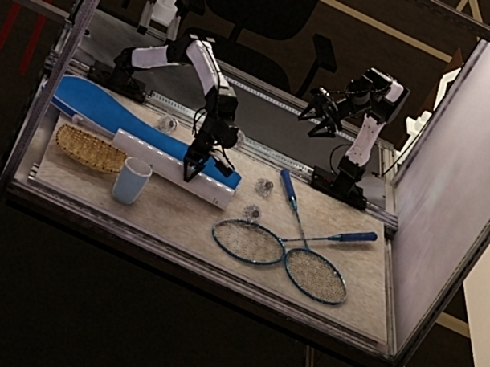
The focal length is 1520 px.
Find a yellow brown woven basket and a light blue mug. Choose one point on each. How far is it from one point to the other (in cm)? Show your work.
Yellow brown woven basket: at (83, 135), depth ≈ 441.4 cm
Light blue mug: at (130, 187), depth ≈ 422.7 cm
Offset in the image plane ≈ 21.4 cm
Depth offset = 441.4 - 422.7 = 18.7 cm
Total distance = sqrt(offset in the image plane^2 + depth offset^2) = sqrt(21.4^2 + 18.7^2) = 28.4 cm
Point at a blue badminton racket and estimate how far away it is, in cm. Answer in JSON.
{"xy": [327, 262], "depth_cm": 451.6}
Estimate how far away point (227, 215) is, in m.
4.488
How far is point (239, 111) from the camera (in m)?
5.098
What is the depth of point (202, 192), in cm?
446.6
